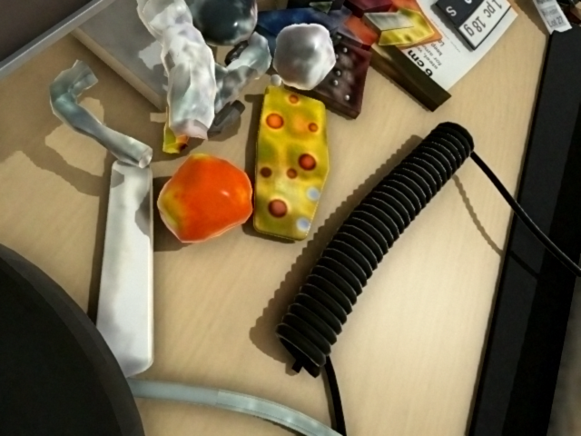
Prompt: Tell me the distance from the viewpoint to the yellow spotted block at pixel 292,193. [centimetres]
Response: 16.3

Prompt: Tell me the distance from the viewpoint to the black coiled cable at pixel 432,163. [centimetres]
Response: 17.3

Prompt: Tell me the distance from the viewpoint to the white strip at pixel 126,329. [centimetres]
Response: 12.7

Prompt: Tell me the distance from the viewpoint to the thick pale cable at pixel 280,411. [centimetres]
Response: 13.1

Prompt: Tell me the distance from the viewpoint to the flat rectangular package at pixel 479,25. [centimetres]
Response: 23.5

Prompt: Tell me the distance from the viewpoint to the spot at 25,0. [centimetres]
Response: 6.1

